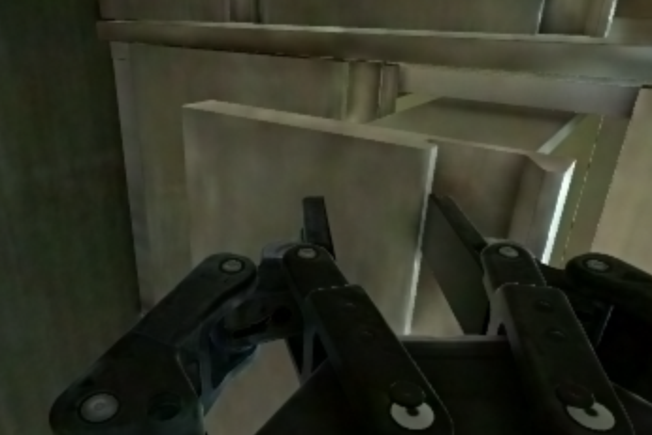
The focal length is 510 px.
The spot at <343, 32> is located two hundred seventy-one millimetres from the end effector's fingertips.
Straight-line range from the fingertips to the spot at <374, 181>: fourteen millimetres.
